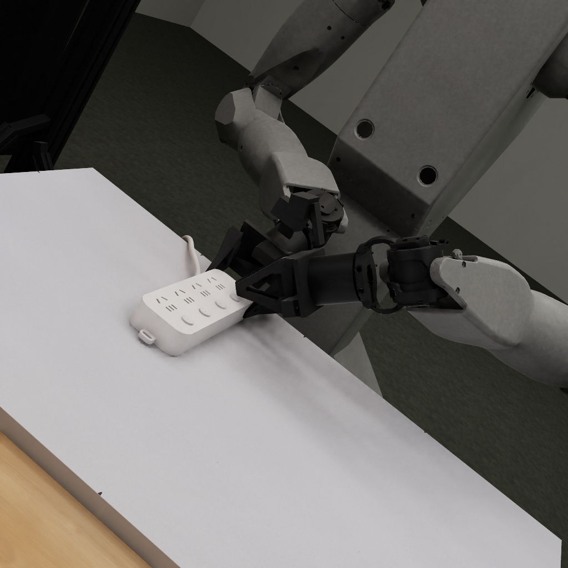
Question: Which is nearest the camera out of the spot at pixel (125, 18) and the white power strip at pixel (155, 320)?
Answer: white power strip at pixel (155, 320)

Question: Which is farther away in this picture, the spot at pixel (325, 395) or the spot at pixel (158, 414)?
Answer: spot at pixel (325, 395)

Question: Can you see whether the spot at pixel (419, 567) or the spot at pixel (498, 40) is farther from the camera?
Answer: spot at pixel (498, 40)

